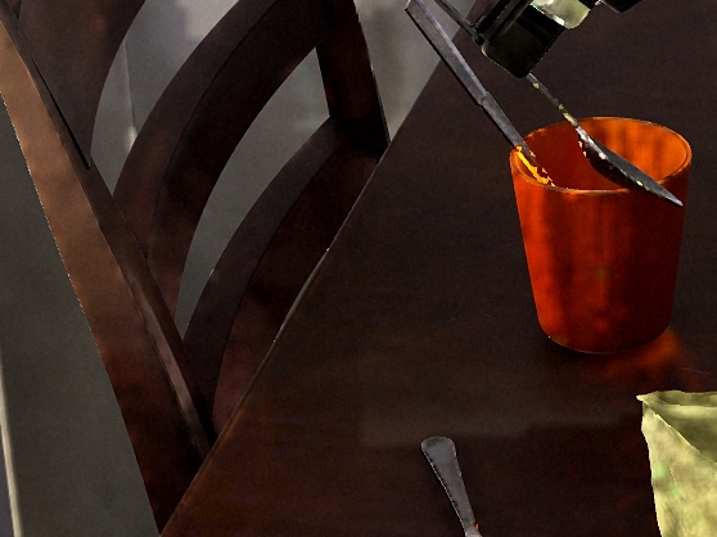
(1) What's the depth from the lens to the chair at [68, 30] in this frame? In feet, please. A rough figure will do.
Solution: 4
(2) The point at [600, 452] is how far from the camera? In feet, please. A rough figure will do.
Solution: 4
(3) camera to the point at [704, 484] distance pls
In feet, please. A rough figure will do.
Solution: 3
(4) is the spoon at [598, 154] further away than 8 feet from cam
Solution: Nope.
